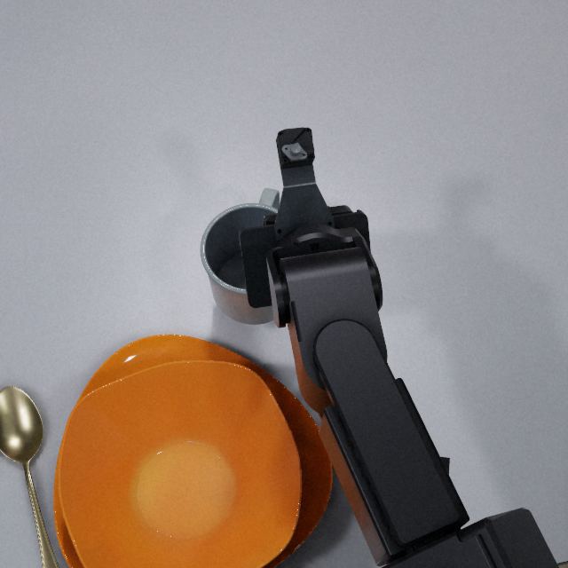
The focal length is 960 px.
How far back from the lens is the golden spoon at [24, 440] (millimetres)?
864
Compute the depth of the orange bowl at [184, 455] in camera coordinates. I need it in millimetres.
847
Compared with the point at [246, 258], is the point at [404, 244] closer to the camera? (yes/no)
No
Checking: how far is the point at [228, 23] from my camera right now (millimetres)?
1091
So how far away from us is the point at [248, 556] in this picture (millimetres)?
764
